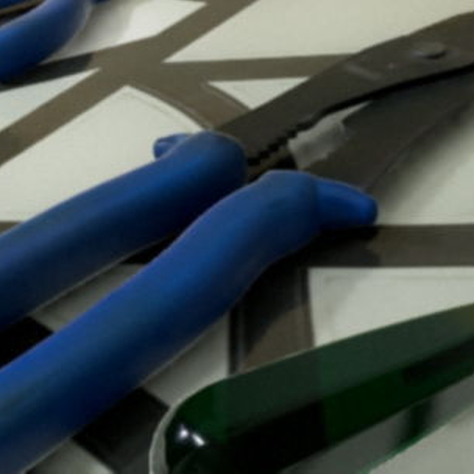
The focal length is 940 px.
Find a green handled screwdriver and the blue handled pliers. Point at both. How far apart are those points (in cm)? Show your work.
Green handled screwdriver: at (317, 426), depth ≈ 15.4 cm
Blue handled pliers: at (186, 273), depth ≈ 20.1 cm
Offset in the image plane ≈ 3.1 cm
Depth offset = 20.1 - 15.4 = 4.7 cm
Distance = √(offset in the image plane² + depth offset²) = √(3.1² + 4.7²) = 5.6 cm
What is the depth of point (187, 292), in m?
0.20
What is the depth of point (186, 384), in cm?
19.6
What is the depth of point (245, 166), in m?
0.25
